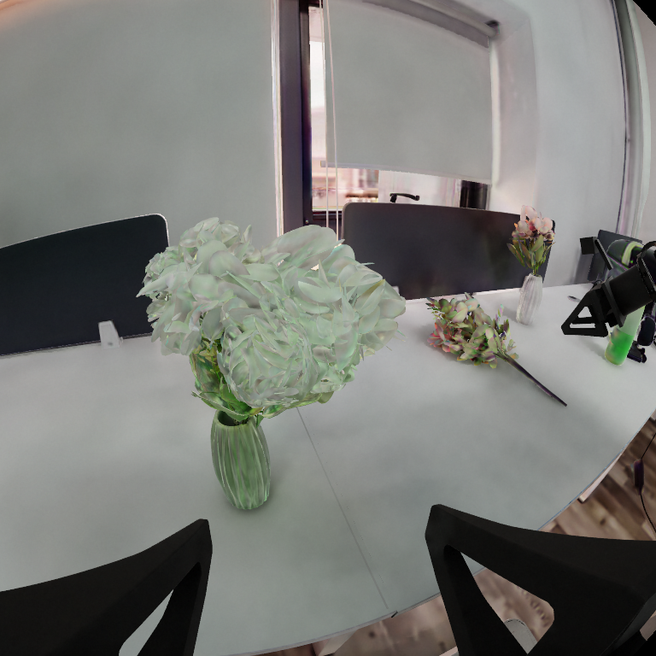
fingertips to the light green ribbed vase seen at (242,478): 210 millimeters.
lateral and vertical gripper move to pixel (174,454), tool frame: Left: 160 millimeters, then down: 126 millimeters.
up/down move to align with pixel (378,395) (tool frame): Down: 79 millimeters.
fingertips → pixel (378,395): 416 millimeters.
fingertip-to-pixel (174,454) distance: 346 millimeters.
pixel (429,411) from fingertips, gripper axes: Right: 194 millimeters, then down: 94 millimeters, then forward: 349 millimeters.
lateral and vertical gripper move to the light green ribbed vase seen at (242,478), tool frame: Left: 55 millimeters, then down: 93 millimeters.
